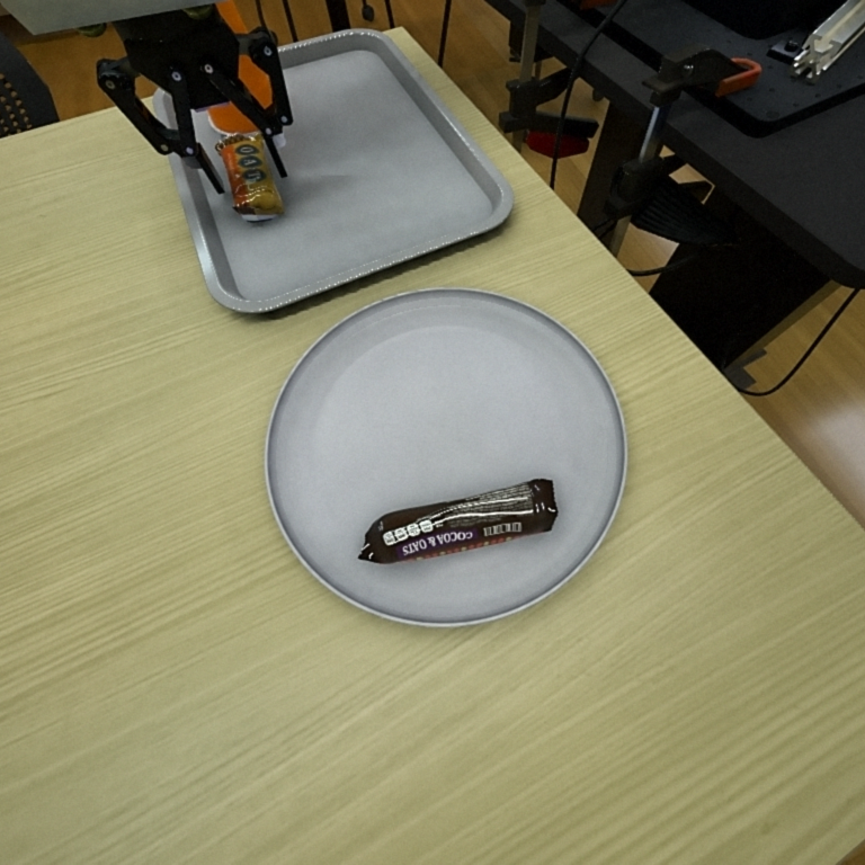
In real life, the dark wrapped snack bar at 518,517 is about 131 mm long.
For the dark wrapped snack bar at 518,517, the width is 37 mm.
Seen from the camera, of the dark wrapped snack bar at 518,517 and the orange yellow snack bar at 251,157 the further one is the orange yellow snack bar.
